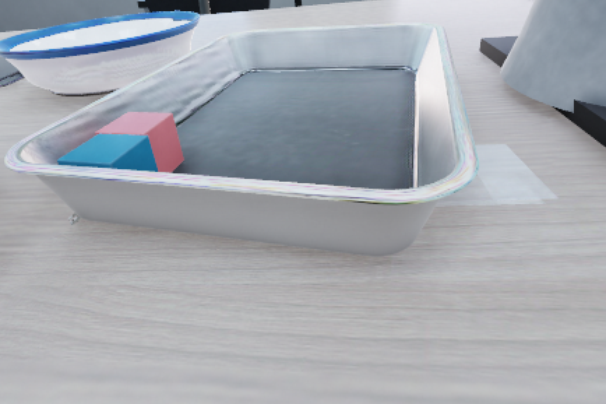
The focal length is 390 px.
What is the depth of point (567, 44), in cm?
16.1
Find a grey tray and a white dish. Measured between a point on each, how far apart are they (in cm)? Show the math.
Grey tray: at (451, 158), depth ≈ 9.4 cm
White dish: at (105, 49), depth ≈ 23.1 cm
Gap in the image plane ≈ 16.2 cm
Depth gap = 23.1 - 9.4 = 13.7 cm
Total distance = √(gap in the image plane² + depth gap²) = √(16.2² + 13.7²) = 21.2 cm
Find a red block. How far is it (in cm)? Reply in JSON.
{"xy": [144, 120], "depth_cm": 14.3}
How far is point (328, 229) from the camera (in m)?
0.096
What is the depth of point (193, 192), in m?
0.099
